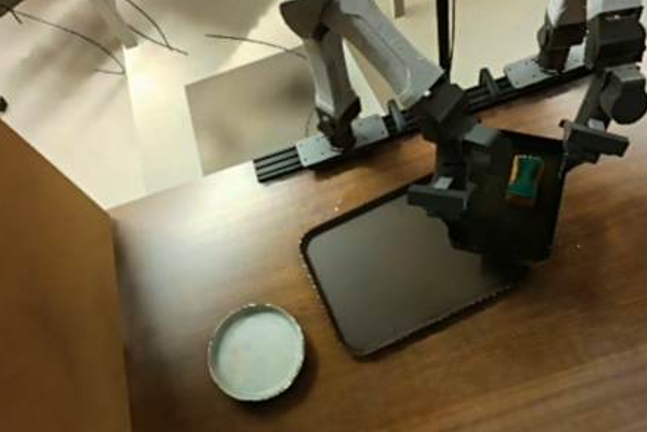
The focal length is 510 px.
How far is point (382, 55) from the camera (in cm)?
73.1
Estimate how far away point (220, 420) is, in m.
0.975
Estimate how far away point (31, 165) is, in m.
0.926
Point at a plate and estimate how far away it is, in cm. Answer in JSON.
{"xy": [247, 365], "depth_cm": 99.0}
